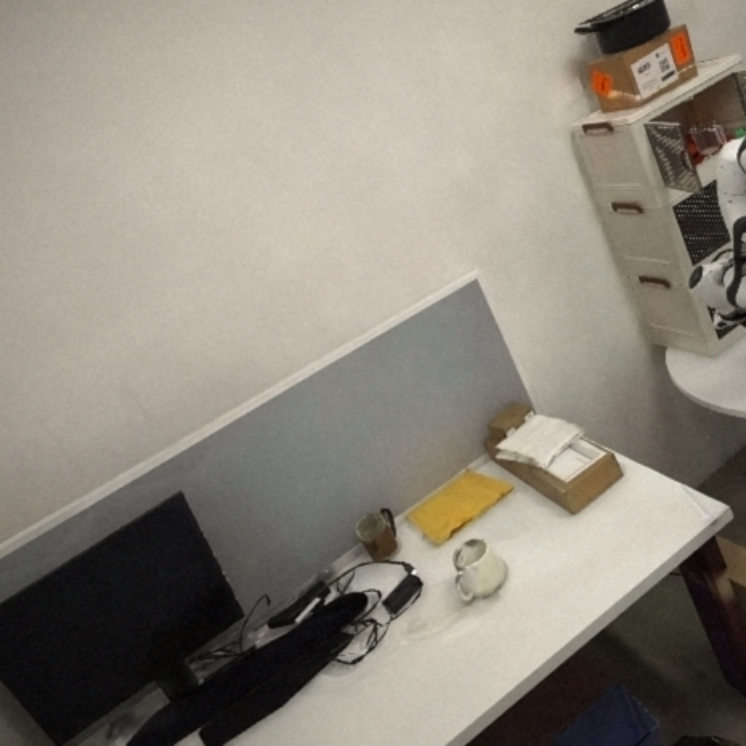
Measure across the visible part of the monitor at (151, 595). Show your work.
Actual span ≈ 51.9 cm
Opposite edges: (110, 534), (226, 708)
Apparent span = sqrt((226 - 110)^2 + (708 - 534)^2) = 209 px
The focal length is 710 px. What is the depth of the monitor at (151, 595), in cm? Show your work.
Depth = focal length * actual span / apparent span = 710 * 51.9 / 209 = 176.3 cm
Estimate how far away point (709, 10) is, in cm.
249.8
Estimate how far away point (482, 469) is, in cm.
223.8
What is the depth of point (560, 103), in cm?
228.0
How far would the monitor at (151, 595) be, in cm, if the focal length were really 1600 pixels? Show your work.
Depth = focal length * actual span / apparent span = 1600 * 51.9 / 209 = 397.3 cm
